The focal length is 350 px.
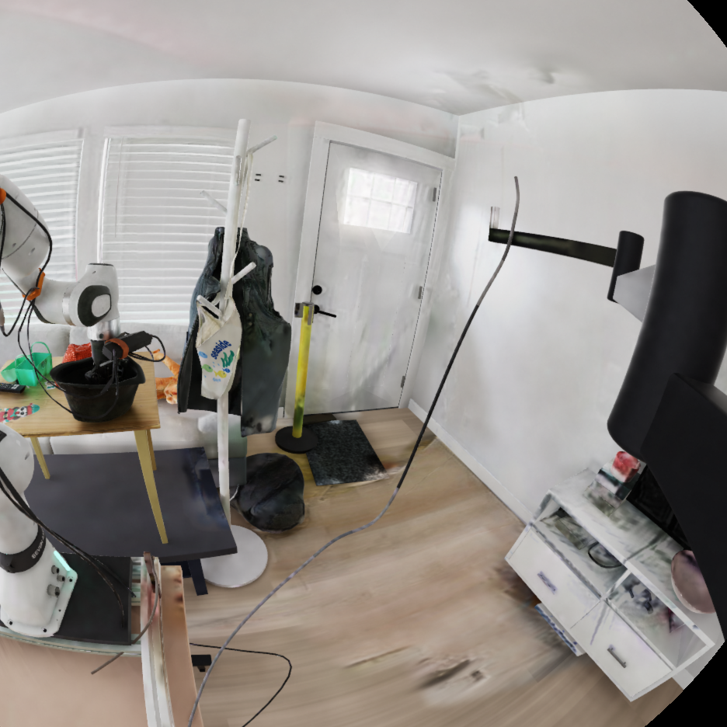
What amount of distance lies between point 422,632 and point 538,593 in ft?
1.950

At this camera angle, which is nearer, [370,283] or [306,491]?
[306,491]

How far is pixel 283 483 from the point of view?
1818 mm

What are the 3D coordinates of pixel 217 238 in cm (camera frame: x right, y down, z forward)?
(-42.2, -36.8, 90.1)

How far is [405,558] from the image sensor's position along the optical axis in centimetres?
156.2

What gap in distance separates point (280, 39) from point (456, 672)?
9.348ft

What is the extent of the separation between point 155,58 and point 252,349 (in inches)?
63.05

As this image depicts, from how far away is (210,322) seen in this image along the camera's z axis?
954mm

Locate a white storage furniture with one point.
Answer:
[600,613]

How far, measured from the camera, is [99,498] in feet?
3.198

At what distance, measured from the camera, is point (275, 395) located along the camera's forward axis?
3.823 ft

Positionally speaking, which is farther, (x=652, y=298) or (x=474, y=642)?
(x=474, y=642)

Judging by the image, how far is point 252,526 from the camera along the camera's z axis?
5.171 feet

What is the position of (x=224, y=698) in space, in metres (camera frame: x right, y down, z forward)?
(-0.430, 1.208, 0.742)

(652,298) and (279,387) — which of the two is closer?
(652,298)

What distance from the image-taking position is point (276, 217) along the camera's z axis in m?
1.962

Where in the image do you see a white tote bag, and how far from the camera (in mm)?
[224, 360], 946 mm

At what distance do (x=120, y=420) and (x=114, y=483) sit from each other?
2.083 ft

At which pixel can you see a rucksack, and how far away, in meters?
(280, 509), 1.637 meters

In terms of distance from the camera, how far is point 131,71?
104.2cm
